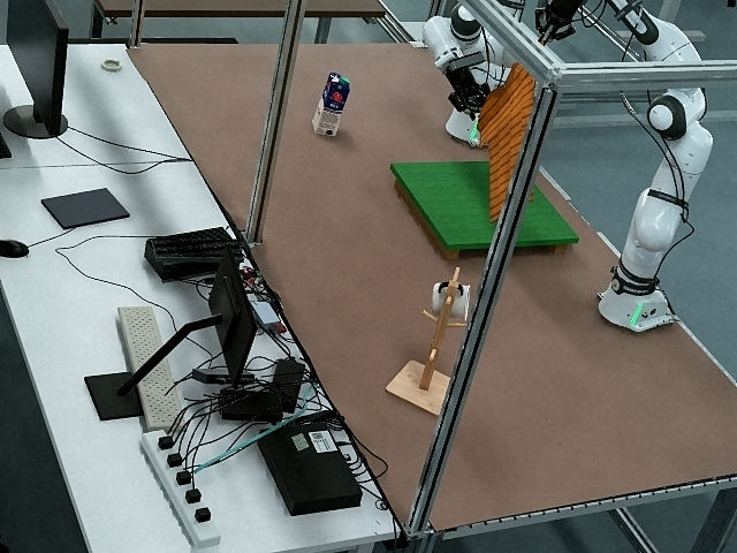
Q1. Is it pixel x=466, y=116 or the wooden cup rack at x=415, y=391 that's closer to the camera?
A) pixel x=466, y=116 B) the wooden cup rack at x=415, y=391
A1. B

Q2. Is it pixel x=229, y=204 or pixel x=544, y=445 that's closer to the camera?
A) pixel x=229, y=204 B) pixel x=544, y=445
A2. B

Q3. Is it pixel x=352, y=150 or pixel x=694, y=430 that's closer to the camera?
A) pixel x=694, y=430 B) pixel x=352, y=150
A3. A

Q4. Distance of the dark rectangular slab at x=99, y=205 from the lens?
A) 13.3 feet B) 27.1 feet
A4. A

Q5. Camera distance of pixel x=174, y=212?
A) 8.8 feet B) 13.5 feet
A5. B

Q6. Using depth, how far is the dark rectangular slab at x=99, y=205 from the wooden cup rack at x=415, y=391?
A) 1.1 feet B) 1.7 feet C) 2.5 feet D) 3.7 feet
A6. D

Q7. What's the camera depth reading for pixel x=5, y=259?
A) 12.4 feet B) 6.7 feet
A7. A

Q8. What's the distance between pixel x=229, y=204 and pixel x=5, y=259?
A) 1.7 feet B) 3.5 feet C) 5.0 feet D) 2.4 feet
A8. D

